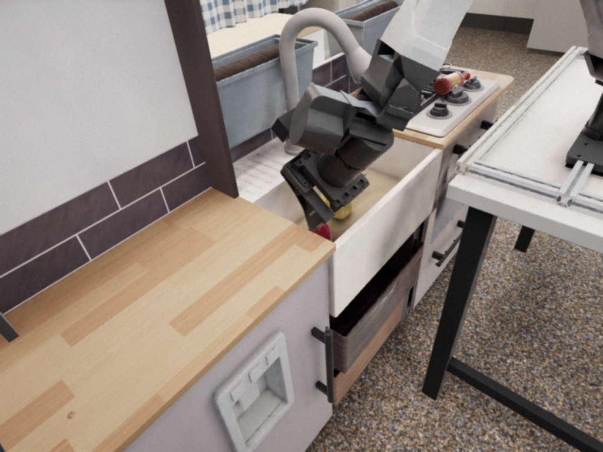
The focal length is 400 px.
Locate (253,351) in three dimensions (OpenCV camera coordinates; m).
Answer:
(-0.059, 0.156, 0.495)

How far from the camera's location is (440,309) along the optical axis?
108.5 cm

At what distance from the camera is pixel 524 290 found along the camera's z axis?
1.116 meters

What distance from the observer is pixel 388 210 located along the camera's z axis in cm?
63.6

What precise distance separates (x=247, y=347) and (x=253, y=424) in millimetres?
187

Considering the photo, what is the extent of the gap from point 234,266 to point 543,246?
111.2 centimetres

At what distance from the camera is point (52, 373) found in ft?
1.350

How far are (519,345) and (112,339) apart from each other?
37.07 inches

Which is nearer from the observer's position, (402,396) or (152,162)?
(152,162)

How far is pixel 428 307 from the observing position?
1092 mm

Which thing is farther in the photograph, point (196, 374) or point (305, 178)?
point (305, 178)

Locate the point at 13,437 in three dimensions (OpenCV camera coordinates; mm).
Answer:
(-262, 193, 363)

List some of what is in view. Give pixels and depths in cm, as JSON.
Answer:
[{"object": "red bottle", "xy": [446, 83], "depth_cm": 79.8}, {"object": "faucet", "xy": [291, 89], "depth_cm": 65.0}]

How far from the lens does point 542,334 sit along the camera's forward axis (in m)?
1.006

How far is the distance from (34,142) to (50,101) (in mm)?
47

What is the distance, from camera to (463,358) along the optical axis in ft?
3.184

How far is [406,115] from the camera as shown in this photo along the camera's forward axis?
44.7 cm

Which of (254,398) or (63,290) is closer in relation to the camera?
(63,290)
